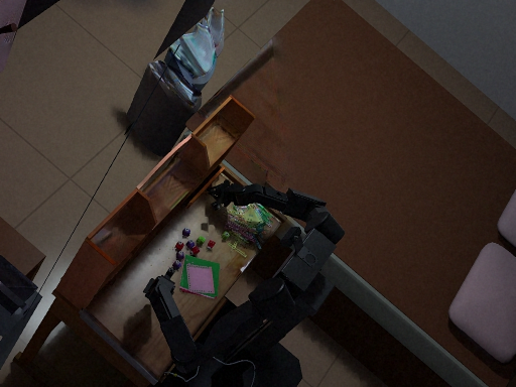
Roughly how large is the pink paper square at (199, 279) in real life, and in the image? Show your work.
Real size: about 9.7 cm
Endpoints: (187, 278), (210, 281)
Size in pixels = sqrt((210 - 187)^2 + (281 - 278)^2) = 23 px
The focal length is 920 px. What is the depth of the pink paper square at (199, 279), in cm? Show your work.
Distance from the camera = focal length * real size / size in pixels = 920 * 9.7 / 23 = 388.0 cm
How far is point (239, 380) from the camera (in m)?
4.129
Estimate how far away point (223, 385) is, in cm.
406.5
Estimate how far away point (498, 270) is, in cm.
465.0
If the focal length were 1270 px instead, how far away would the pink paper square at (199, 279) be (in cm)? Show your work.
Distance from the camera = focal length * real size / size in pixels = 1270 * 9.7 / 23 = 535.6 cm
